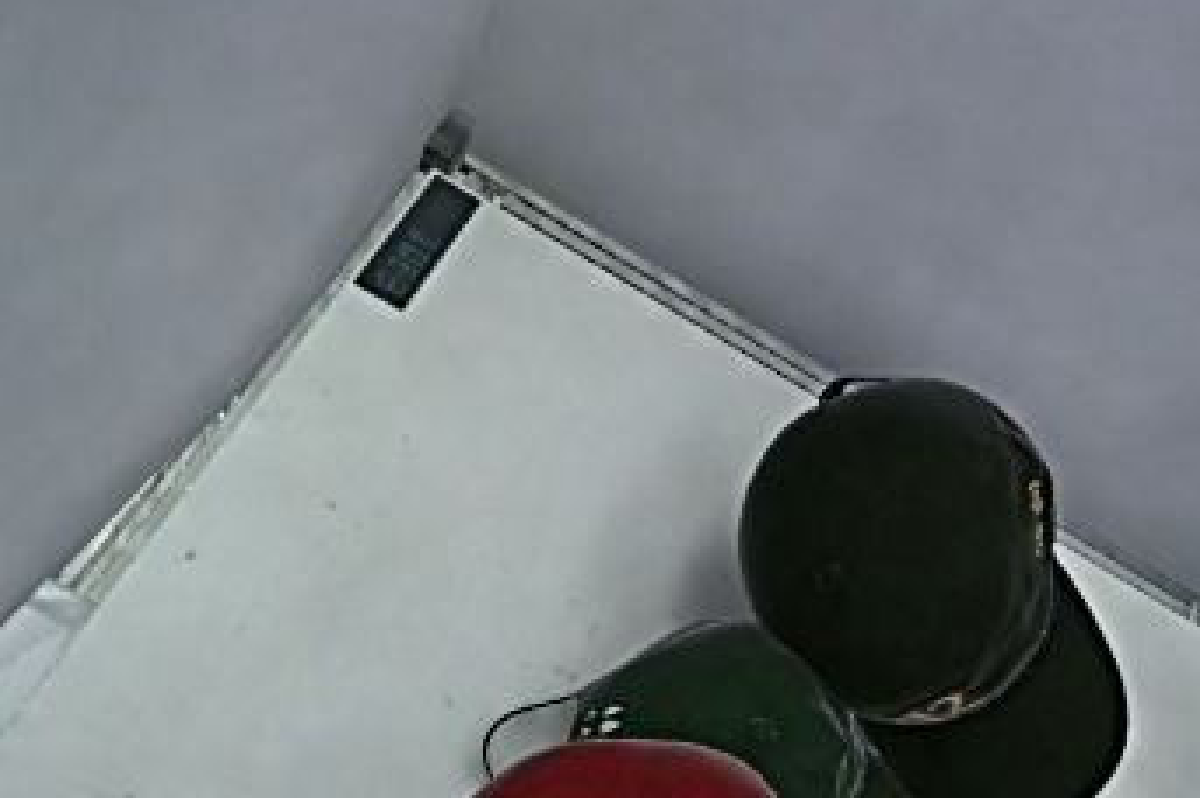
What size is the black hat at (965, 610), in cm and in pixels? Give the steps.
Real span ≈ 27.5 cm
Endpoints: (794, 418), (1112, 776)
Span in pixels = sqrt((1112 - 794)^2 + (776 - 418)^2) = 479 px
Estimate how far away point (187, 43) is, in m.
0.451
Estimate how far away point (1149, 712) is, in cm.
91.5
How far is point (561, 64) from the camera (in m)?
0.839
